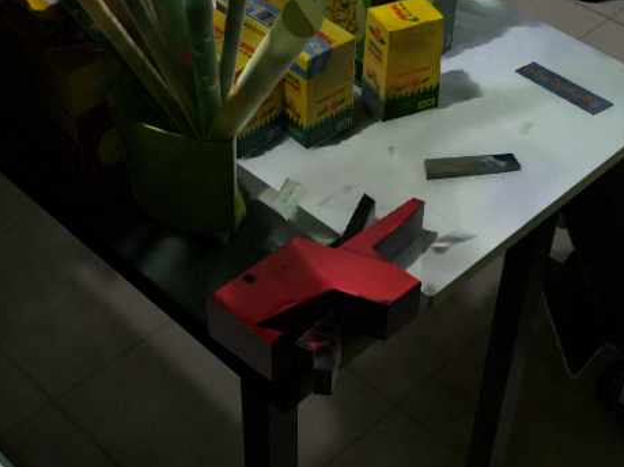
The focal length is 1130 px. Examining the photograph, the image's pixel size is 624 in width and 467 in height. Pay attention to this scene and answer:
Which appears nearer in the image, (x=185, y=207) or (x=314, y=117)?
(x=185, y=207)

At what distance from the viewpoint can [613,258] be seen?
166.7cm

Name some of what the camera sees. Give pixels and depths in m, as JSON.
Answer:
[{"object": "dark green container", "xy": [205, 183], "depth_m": 1.037}, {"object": "long green cylinders", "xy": [279, 60], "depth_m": 0.734}, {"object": "yellow box", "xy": [388, 46], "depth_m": 1.149}]

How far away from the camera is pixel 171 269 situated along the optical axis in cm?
105.9

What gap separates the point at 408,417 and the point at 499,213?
31.37 inches

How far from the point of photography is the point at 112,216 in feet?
3.641

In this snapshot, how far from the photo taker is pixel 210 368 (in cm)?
191.4

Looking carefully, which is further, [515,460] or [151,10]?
[515,460]

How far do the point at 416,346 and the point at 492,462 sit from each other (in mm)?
289

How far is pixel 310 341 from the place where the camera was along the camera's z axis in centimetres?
95.3

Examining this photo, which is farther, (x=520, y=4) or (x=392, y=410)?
(x=520, y=4)

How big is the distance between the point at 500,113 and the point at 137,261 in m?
0.435

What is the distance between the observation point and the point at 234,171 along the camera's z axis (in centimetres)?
102.9

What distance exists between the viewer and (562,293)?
1870 mm

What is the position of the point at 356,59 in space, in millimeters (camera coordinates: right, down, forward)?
(49, -192, 1238)

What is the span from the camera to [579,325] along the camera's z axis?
1.822 meters

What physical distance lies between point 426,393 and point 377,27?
87.6 cm

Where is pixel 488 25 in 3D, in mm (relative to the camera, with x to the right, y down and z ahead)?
(211, -249, 1352)
